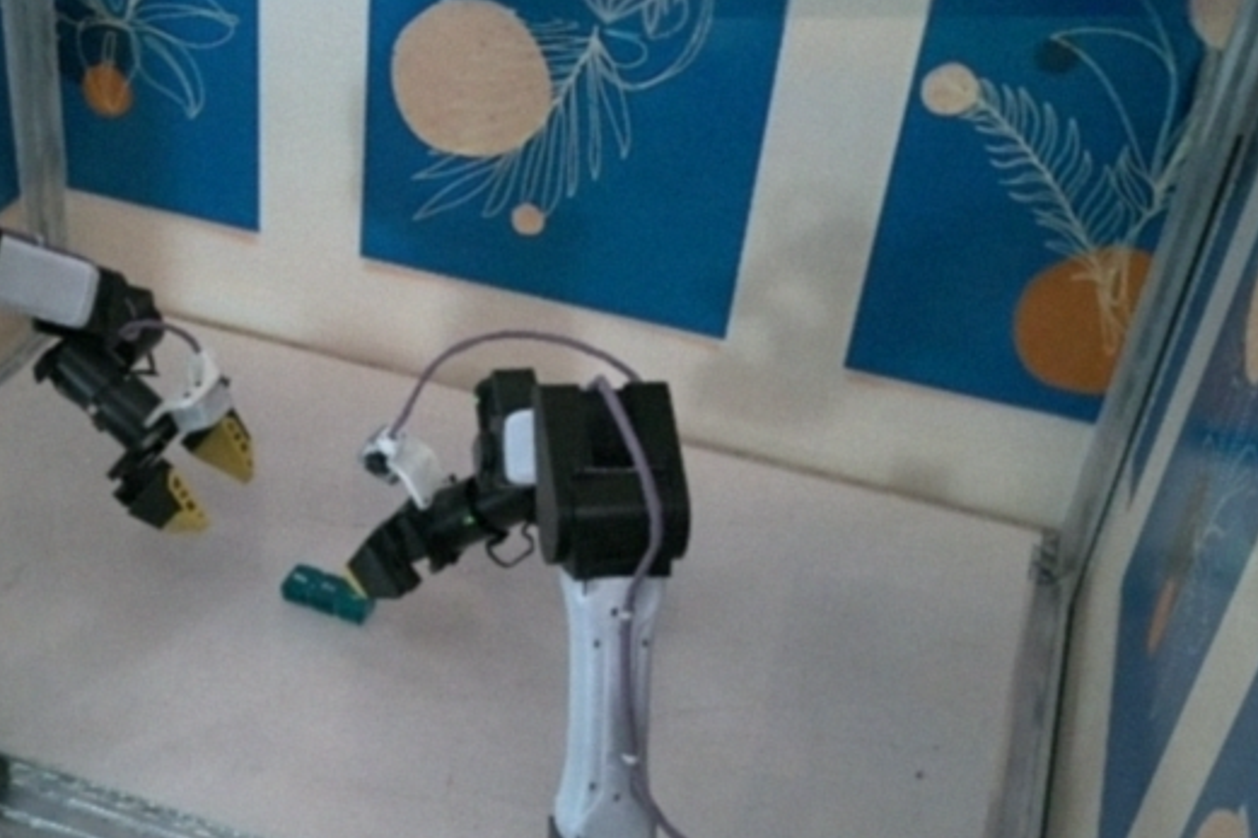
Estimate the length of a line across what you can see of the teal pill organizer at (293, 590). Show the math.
Real span ~ 8.9 cm
Opposite edges: (285, 579), (374, 608)
Apparent span = sqrt((374 - 285)**2 + (608 - 579)**2) = 94 px
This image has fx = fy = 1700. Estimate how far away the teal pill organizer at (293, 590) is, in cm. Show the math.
Distance = focal length * real span / apparent span = 1700 * 8.9 / 94 = 161.0 cm
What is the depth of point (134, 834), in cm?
138.6
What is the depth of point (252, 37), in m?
1.811
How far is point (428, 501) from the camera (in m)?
1.472
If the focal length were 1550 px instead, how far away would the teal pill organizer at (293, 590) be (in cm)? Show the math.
Distance = focal length * real span / apparent span = 1550 * 8.9 / 94 = 146.8 cm
